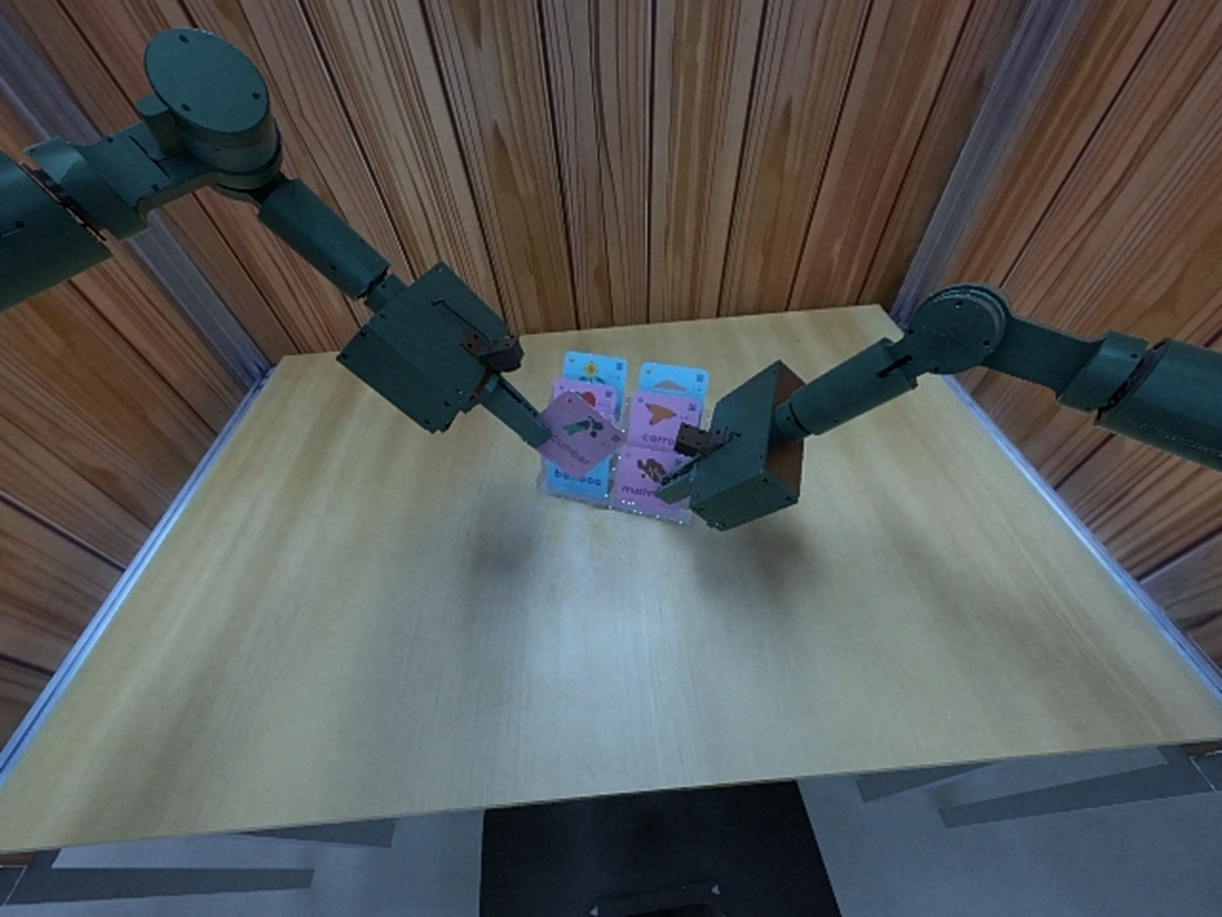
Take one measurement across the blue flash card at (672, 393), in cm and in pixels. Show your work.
Actual span ≈ 8.0 cm
Opposite edges: (638, 388), (704, 399)
Span in pixels = √((704 - 638)² + (399 - 388)²) = 67 px
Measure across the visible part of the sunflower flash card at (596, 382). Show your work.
Actual span ≈ 7.8 cm
Opposite edges: (563, 378), (623, 386)
Span in pixels = √((623 - 563)² + (386 - 378)²) = 61 px
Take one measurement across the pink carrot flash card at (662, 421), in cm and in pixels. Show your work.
Actual span ≈ 6.8 cm
Opposite edges: (658, 450), (667, 395)
Span in pixels = √((667 - 658)² + (450 - 395)²) = 56 px
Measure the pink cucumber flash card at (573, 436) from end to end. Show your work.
Actual span ≈ 7.8 cm
Opposite edges: (542, 410), (601, 460)
Span in pixels = √((601 - 542)² + (460 - 410)²) = 77 px
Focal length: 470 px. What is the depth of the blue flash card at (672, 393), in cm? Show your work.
Depth = focal length · actual span / span in pixels = 470 · 8.0 / 67 = 56.1 cm
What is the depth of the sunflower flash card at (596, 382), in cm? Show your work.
Depth = focal length · actual span / span in pixels = 470 · 7.8 / 61 = 60.1 cm
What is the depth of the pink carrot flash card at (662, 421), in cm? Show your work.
Depth = focal length · actual span / span in pixels = 470 · 6.8 / 56 = 57.1 cm
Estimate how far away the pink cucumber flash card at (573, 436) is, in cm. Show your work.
Depth = focal length · actual span / span in pixels = 470 · 7.8 / 77 = 47.6 cm
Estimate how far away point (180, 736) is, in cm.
44.3
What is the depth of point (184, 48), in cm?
25.0
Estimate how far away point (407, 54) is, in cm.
54.4
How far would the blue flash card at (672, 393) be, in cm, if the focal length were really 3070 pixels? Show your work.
Depth = focal length · actual span / span in pixels = 3070 · 8.0 / 67 = 366.6 cm
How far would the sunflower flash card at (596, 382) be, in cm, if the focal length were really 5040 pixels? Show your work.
Depth = focal length · actual span / span in pixels = 5040 · 7.8 / 61 = 644.5 cm
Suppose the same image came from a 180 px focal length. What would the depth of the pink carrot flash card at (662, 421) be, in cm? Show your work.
Depth = focal length · actual span / span in pixels = 180 · 6.8 / 56 = 21.9 cm
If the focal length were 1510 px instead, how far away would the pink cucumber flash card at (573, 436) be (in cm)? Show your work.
Depth = focal length · actual span / span in pixels = 1510 · 7.8 / 77 = 153.0 cm
